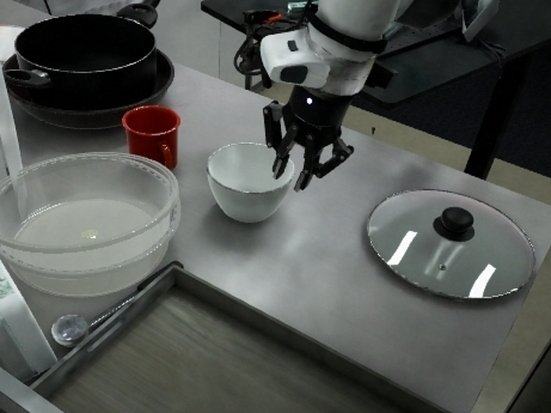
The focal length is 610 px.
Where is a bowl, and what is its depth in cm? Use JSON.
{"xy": [126, 210], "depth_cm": 90.2}
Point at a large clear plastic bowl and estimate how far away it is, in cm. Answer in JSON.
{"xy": [74, 280], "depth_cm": 75.5}
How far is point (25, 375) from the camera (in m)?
0.677
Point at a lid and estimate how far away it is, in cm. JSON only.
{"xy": [488, 251], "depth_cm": 86.5}
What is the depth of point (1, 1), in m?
1.466
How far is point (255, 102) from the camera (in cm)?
119.2
